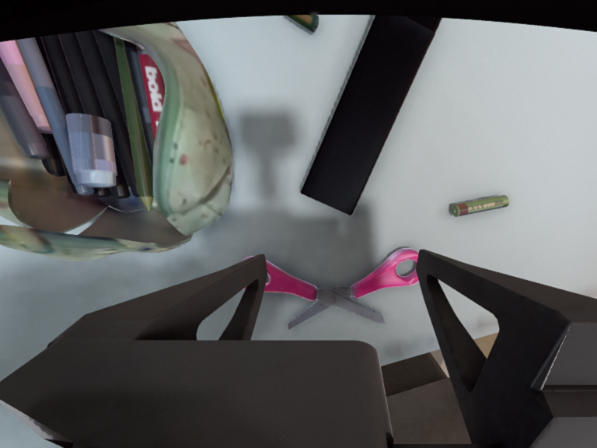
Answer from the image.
1. I need to know which of the short grey cylinder at x=92, y=151 and point x=222, y=301 is farther from the camera. Format: JSON
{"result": "short grey cylinder at x=92, y=151"}
2. what is distance between the black remote control at x=369, y=119 and the green writing utensil at x=138, y=160
In mm, please. Format: JSON
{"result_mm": 157}
3. Estimate the distance between the camera and point x=213, y=390. In mm, please. Format: JSON
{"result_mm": 45}
4. I need to know: is the green writing utensil at x=138, y=160 nearer the camera than point x=528, y=434 is? Format: JSON
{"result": false}
5. Work out how far the pink scissors at x=277, y=274 is from the camera's viewpoint. In mm, please. Format: JSON
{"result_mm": 188}
6. Measure the straight-line distance from the pink scissors at x=277, y=274 to the short grey cylinder at x=92, y=151. In mm, please. Format: JSON
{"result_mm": 141}
